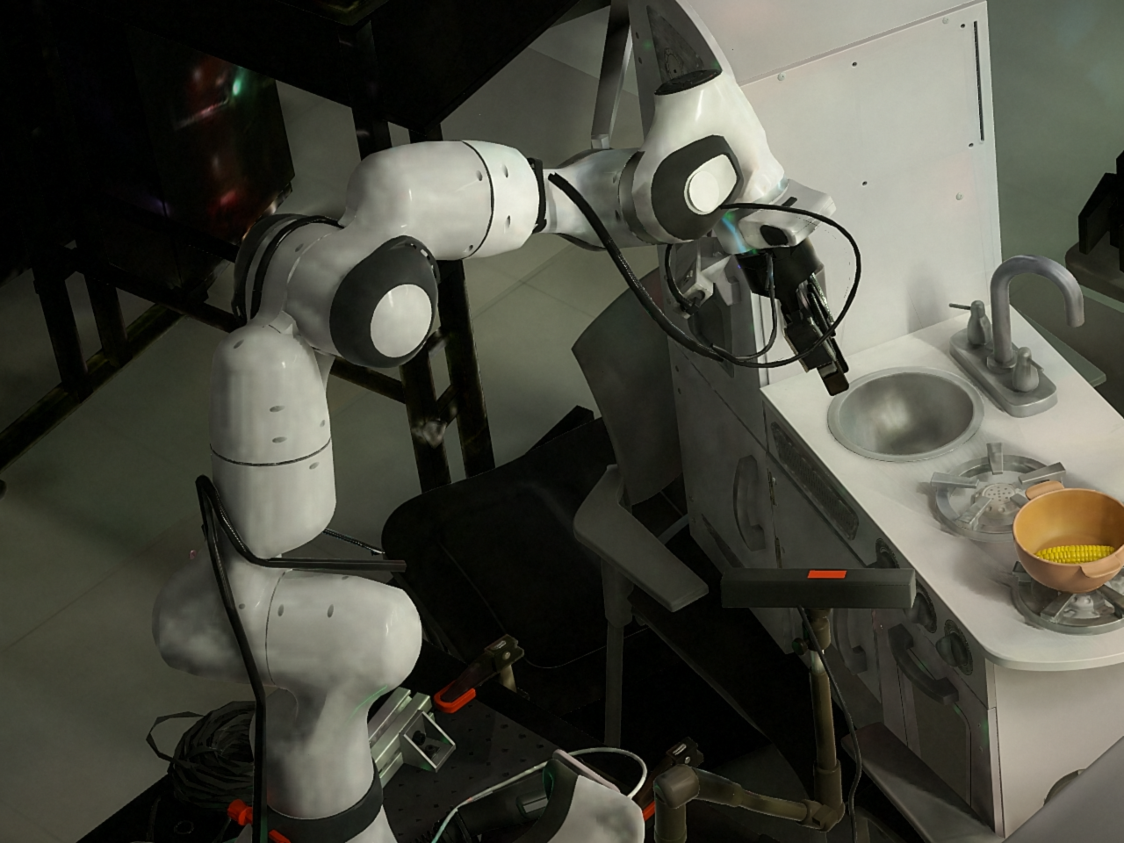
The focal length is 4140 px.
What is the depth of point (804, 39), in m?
4.280
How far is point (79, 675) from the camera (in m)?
5.552
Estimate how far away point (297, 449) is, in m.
3.716
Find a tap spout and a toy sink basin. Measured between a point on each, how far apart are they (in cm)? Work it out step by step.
Tap spout: at (1001, 278), depth ≈ 432.5 cm
Toy sink basin: at (897, 411), depth ≈ 445.1 cm
Difference across the image ≈ 17.0 cm
Depth difference = 445.1 - 432.5 = 12.6 cm
Straight-line distance = √(difference across the image² + depth difference²) = √(17.0² + 12.6²) = 21.2 cm
